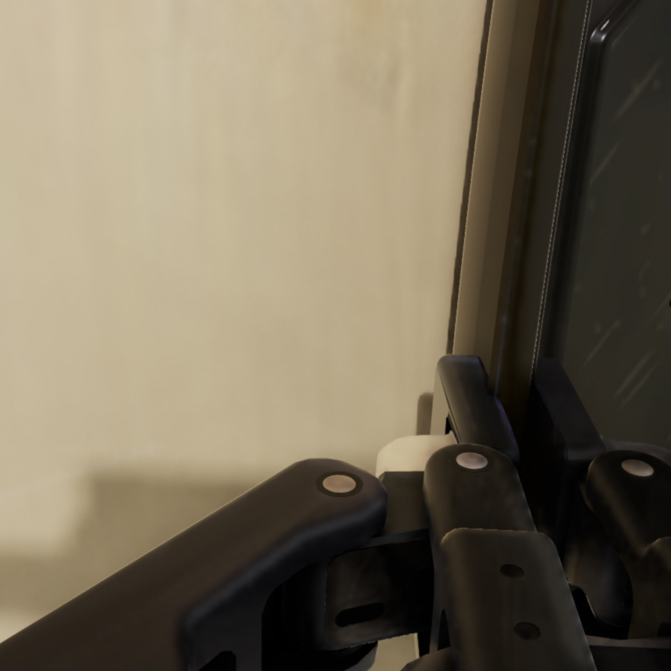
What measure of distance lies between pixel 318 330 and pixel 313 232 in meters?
0.02

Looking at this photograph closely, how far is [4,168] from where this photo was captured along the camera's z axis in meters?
0.15

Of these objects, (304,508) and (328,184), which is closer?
(304,508)

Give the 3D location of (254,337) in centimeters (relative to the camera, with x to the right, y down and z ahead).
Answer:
(-1.5, 0.0, 18.2)

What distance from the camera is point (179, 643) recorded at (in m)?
0.09

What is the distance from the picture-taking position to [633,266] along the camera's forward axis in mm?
205

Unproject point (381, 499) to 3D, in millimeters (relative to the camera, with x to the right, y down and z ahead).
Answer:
(6, 20, 116)

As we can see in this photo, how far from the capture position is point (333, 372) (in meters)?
0.19

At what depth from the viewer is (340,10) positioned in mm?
168

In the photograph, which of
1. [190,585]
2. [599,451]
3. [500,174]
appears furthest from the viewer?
[500,174]

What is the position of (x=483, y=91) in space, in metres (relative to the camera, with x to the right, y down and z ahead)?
(0.027, -0.044, 0.172)

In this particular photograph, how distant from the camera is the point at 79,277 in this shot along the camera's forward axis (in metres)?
0.16

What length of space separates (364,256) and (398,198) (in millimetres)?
13

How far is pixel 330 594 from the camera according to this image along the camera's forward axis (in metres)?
0.12

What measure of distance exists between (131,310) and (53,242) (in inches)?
0.73

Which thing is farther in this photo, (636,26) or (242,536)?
(636,26)

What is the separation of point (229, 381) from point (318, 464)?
64 mm

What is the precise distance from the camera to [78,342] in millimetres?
166

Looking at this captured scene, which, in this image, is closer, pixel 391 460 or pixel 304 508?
pixel 304 508

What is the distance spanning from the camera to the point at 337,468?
0.397 feet

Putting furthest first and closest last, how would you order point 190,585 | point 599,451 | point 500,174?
point 500,174 → point 599,451 → point 190,585

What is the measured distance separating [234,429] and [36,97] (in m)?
0.07

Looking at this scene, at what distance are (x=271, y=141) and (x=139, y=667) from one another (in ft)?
0.35
